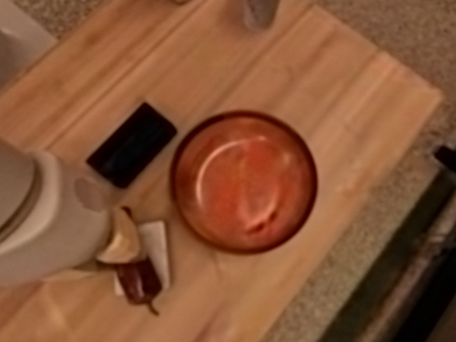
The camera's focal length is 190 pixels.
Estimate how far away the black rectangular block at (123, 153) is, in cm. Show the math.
Real span ≈ 12.9 cm
Edges: (103, 176), (161, 114)
Span in pixels = √((161 − 103)² + (176 − 114)²) = 85 px
Depth = focal length × real span / span in pixels = 190 × 12.9 / 85 = 28.8 cm
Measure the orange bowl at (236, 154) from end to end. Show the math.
Real span ≈ 21.0 cm
Edges: (168, 182), (318, 182)
Span in pixels = 318 − 168 = 150 px
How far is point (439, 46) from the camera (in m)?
0.895
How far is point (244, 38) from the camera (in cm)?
35.9
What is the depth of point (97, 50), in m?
0.351
